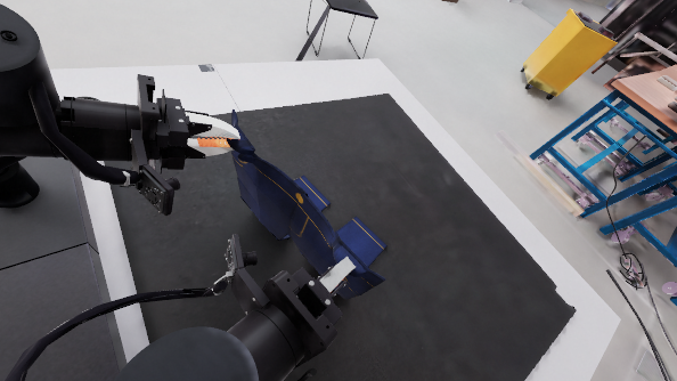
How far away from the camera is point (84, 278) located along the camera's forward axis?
1.410 feet

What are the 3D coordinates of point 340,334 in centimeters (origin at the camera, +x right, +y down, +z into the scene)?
(0.2, 30.0, 54.6)

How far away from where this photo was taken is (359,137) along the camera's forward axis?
3.048 ft

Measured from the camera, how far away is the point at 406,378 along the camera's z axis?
53.9cm

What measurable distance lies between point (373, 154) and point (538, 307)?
65.6 centimetres

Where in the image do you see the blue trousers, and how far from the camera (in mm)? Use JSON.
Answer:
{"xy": [290, 197], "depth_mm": 367}

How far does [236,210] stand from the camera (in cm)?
62.9

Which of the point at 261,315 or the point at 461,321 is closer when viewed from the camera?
the point at 261,315

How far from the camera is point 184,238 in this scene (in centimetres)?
55.5

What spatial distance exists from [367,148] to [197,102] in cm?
55.0

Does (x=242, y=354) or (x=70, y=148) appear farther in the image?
(x=70, y=148)

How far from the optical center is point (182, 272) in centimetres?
51.9

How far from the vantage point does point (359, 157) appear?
34.24 inches

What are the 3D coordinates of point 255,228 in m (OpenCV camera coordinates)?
(-0.196, 0.089, 0.619)

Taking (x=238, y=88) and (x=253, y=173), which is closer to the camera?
(x=253, y=173)

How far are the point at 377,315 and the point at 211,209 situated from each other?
452mm

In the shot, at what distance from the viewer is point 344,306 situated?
58.2cm

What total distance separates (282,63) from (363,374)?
3.467 feet
